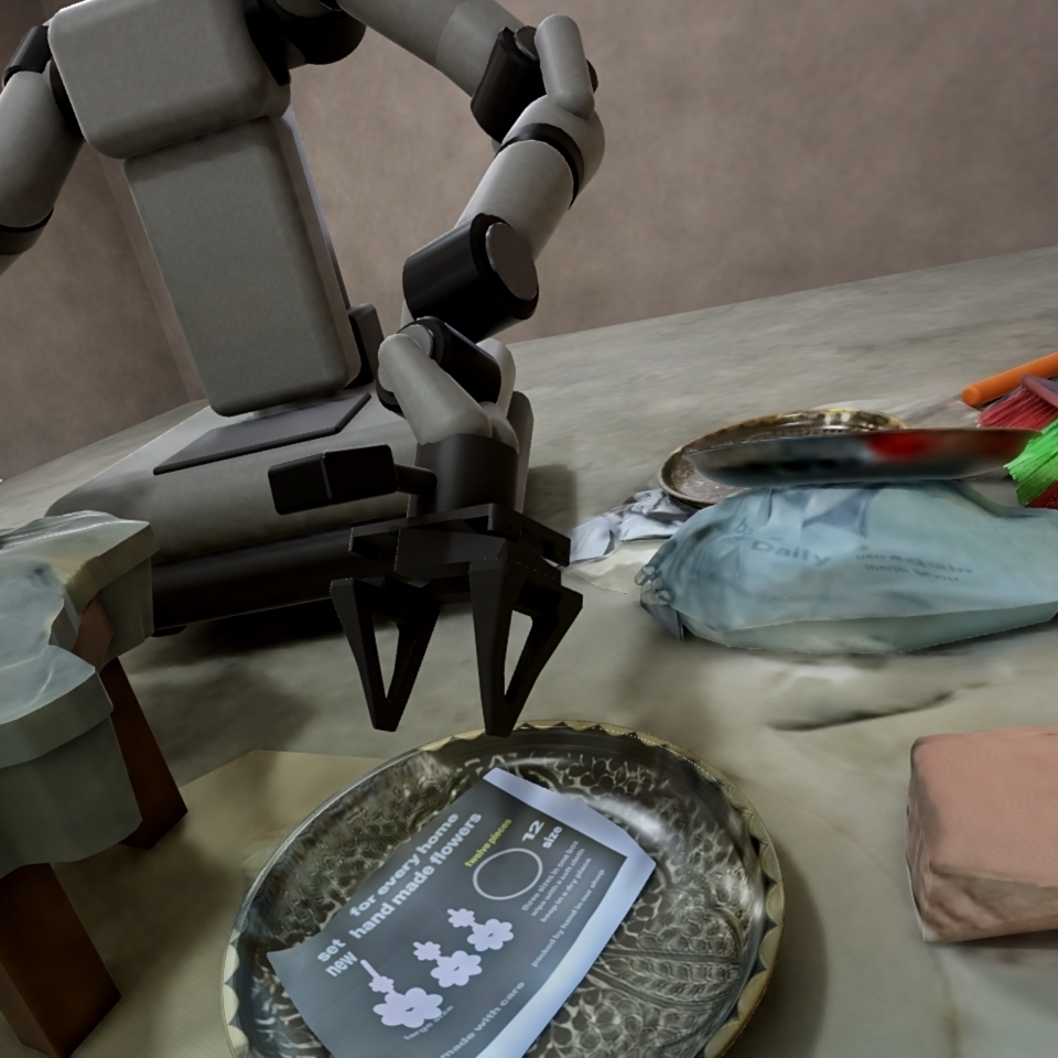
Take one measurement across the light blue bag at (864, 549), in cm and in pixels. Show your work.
Physical size ≈ 12.7 cm
Edges: (864, 481), (864, 653)
Apparent size = 653 − 481 = 172 px
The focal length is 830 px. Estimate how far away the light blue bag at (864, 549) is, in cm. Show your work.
Depth = focal length × physical size ÷ apparent size = 830 × 12.7 ÷ 172 = 61.3 cm
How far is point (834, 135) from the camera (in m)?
1.817
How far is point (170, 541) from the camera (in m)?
0.812
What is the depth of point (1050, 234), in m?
1.724
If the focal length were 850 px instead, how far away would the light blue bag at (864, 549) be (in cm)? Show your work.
Depth = focal length × physical size ÷ apparent size = 850 × 12.7 ÷ 172 = 62.8 cm
